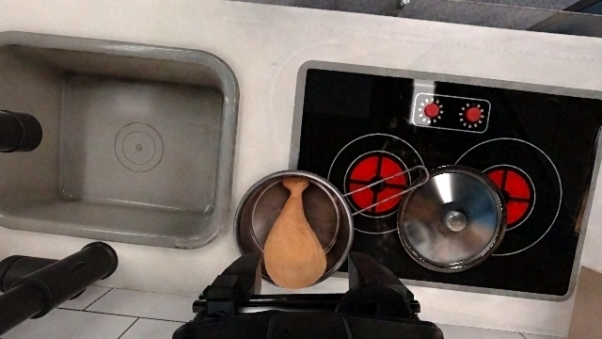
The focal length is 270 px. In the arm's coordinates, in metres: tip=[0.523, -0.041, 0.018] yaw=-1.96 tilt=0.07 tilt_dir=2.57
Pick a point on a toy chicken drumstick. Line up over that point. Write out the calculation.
Toy chicken drumstick: at (301, 256)
Going straight down, the gripper lands at: (305, 248)
Error right in the picture: about -0.003 m
Error up in the picture: about -0.006 m
Picture right, in the arm's axes = (cos(yaw), sin(yaw)) = (cos(-1.96), sin(-1.96)) = (-0.379, -0.925)
Picture up, in the arm's axes = (-sin(yaw), cos(yaw)) = (0.925, -0.379)
Move = error right * picture right + error up * picture up = -0.003 * (-0.379, -0.925) + (-0.006) * (0.925, -0.379) = (-0.004, 0.005) m
Goal = tip + move = (0.523, -0.041) + (-0.004, 0.005) = (0.519, -0.036) m
Distance to move = sqrt((-0.004)^2 + 0.005^2) = 0.006 m
Lined up already (within 0.02 m)? 0.006 < 0.02, so yes
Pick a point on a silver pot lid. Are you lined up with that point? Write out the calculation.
Silver pot lid: at (460, 213)
Going straight down, the gripper lands at: (305, 248)
Error right in the picture: about 0.134 m
Error up in the picture: about 0.017 m
Picture right, in the arm's axes = (cos(yaw), sin(yaw)) = (cos(-1.96), sin(-1.96)) = (-0.379, -0.925)
Picture up, in the arm's axes = (-sin(yaw), cos(yaw)) = (0.925, -0.379)
Move = error right * picture right + error up * picture up = 0.134 * (-0.379, -0.925) + 0.017 * (0.925, -0.379) = (-0.035, -0.130) m
Goal = tip + move = (0.523, -0.041) + (-0.035, -0.130) = (0.488, -0.171) m
Distance to move = sqrt((-0.035)^2 + (-0.130)^2) = 0.135 m
Lined up (within 0.02 m)? 0.135 >= 0.02, so no
